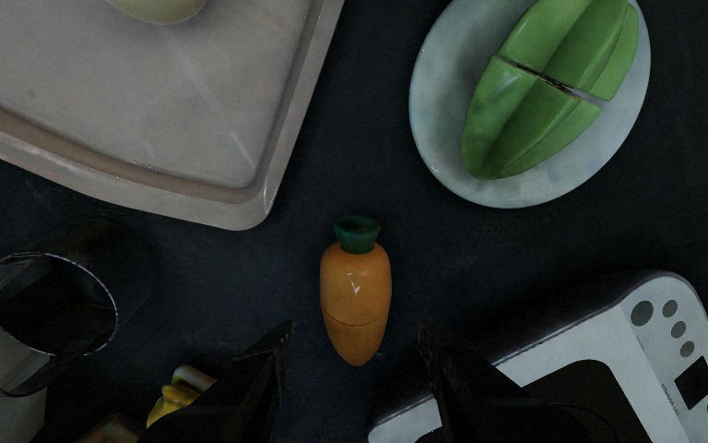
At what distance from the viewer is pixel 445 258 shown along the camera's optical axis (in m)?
0.198

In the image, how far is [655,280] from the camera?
0.567 feet

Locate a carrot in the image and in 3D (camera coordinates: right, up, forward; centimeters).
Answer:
(360, 332), at (0.3, -5.2, 17.3)

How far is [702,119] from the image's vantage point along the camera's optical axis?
17.2cm

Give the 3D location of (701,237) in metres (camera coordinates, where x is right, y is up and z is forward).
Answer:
(0.181, -0.008, 0.195)

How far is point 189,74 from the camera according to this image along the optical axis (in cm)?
16.0

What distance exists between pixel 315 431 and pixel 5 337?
18.4 centimetres

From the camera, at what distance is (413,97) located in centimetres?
15.7

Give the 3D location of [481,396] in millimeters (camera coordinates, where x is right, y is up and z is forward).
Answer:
(36, -50, 106)

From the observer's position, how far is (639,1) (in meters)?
0.154

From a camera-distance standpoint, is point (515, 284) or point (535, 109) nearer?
point (535, 109)

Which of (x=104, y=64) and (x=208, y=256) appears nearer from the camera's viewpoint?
(x=104, y=64)

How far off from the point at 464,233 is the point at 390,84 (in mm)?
83

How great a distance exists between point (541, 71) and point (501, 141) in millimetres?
27

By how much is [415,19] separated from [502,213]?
0.100 metres

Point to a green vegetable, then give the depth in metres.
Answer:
(595,41), 0.117 metres

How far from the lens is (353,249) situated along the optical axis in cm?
16.5

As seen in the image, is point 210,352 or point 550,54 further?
point 210,352

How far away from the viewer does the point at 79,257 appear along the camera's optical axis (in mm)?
157
